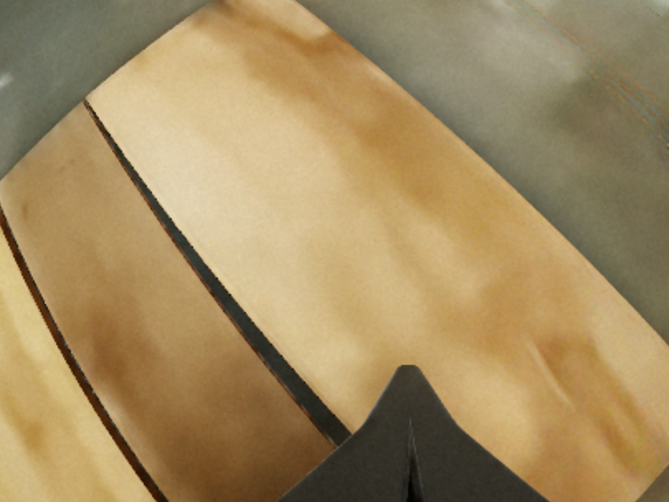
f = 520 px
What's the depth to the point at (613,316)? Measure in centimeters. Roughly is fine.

Close to 13 centimeters.

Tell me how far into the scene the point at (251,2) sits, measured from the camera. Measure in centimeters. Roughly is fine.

It's 17 centimeters away.

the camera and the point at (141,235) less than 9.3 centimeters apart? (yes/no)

no

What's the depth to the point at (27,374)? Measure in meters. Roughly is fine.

0.15 meters or so.

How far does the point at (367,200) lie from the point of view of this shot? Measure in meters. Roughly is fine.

Looks like 0.15 meters.

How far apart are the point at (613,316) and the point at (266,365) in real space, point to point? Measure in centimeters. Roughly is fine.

About 10 centimeters.

